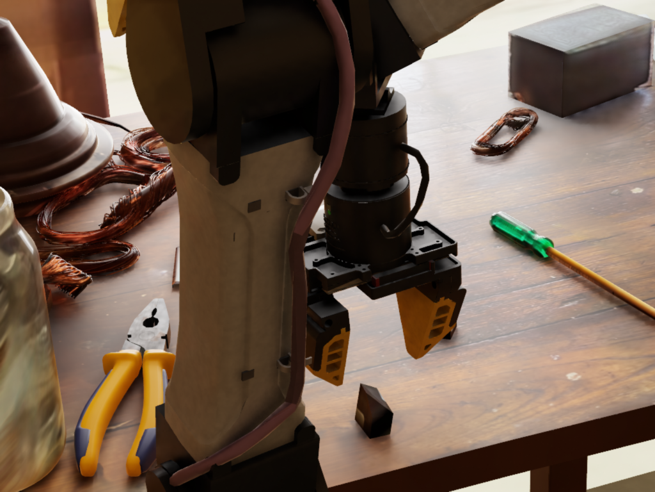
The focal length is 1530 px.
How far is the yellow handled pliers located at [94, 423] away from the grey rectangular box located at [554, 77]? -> I get 2.2 ft.
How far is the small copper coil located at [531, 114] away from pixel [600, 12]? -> I get 0.5 ft.
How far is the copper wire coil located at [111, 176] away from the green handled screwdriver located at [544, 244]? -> I get 1.4 ft.
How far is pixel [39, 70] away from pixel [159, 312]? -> I get 1.1 ft.
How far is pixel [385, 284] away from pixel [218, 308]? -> I get 0.9 ft.
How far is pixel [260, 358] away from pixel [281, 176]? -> I get 0.4 ft.
